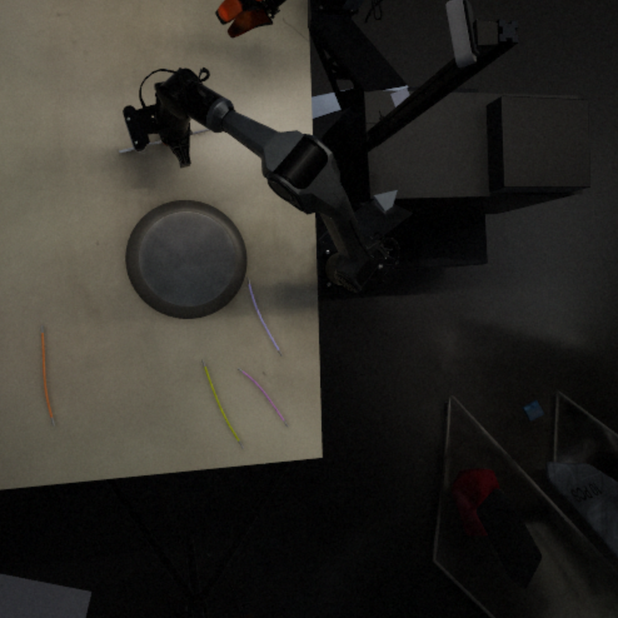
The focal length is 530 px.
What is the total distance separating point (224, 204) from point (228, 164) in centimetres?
8.7

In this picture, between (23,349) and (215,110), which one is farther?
(23,349)

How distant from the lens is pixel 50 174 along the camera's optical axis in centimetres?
105.1

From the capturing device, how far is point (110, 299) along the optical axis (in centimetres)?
108.6

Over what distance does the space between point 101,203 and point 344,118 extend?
717 millimetres

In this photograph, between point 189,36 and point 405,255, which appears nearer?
point 189,36

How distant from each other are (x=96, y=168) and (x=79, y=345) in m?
0.365

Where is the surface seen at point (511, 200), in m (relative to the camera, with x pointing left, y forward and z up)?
(-0.582, 1.520, 0.312)

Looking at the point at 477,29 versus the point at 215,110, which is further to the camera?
the point at 215,110

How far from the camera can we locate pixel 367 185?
1329 millimetres

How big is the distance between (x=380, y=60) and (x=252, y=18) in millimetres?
417

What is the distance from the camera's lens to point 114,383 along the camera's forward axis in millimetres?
1092

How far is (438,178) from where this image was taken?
1.355 m

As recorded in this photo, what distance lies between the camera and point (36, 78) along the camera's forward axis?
104.0cm

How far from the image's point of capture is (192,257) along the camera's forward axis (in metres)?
1.106

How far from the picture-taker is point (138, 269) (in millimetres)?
1080

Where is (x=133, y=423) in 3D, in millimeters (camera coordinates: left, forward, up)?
(369, 1104, -240)
